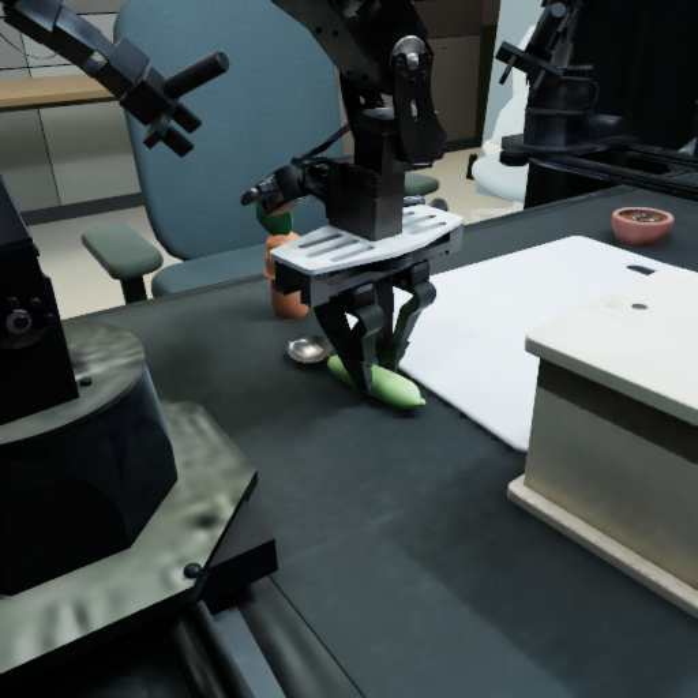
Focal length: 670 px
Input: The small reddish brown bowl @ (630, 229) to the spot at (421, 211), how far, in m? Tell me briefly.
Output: That's roughly 0.38 m.
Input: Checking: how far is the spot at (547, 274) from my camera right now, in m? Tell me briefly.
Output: Looks like 0.70 m.
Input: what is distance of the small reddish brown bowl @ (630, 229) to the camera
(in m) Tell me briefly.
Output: Depth: 0.77 m.
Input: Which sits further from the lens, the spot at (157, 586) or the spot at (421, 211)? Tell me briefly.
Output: The spot at (421, 211) is further.
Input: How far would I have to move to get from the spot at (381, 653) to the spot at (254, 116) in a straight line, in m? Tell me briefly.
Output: My estimate is 1.16 m.
